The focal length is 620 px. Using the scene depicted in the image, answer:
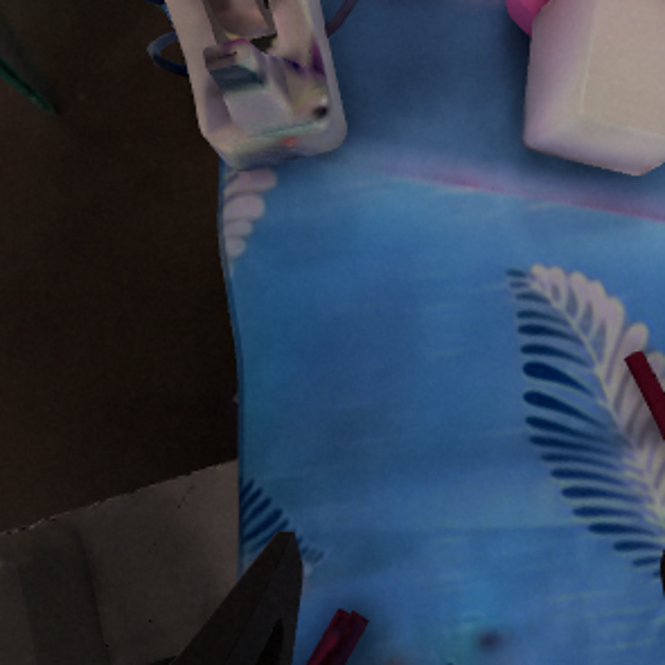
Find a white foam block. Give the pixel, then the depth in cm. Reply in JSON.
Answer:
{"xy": [605, 104], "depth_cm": 18.0}

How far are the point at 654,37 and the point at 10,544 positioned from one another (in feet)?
2.441

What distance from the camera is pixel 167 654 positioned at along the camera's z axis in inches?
29.61

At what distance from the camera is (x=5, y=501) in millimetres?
1105

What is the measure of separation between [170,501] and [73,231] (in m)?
0.565

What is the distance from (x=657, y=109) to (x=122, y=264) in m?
1.022

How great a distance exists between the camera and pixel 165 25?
1.145 metres

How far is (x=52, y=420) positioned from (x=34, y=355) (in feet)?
0.366

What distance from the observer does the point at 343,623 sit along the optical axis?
0.736ft

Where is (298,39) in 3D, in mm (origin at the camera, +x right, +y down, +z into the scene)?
(-9, -108, 235)

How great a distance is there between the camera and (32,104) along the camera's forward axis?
118.8 cm

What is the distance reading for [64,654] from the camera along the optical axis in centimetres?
71.1

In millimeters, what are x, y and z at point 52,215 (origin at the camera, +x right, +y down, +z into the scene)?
(-437, -196, 1151)

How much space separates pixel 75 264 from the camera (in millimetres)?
1128

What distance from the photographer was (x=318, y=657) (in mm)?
225
